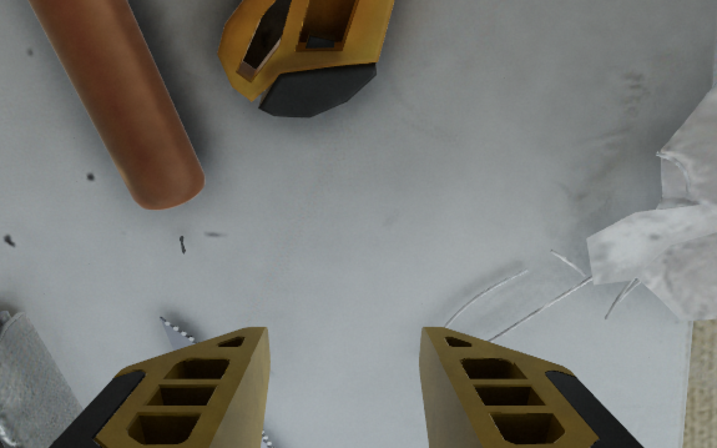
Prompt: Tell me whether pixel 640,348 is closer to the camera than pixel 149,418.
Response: no

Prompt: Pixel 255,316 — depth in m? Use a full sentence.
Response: Measured from the camera, pixel 255,316 is 0.206 m away.

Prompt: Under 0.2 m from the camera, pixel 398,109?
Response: yes

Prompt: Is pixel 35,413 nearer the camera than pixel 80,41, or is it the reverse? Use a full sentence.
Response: Looking at pixel 35,413 and pixel 80,41, the camera sits closer to pixel 80,41.

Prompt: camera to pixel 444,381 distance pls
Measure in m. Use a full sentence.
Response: The depth of pixel 444,381 is 0.126 m.

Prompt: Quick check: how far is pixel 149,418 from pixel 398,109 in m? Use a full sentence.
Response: The distance of pixel 149,418 from pixel 398,109 is about 0.102 m.

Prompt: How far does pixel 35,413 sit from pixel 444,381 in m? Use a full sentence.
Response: A straight line from pixel 444,381 to pixel 35,413 would be 0.148 m long.

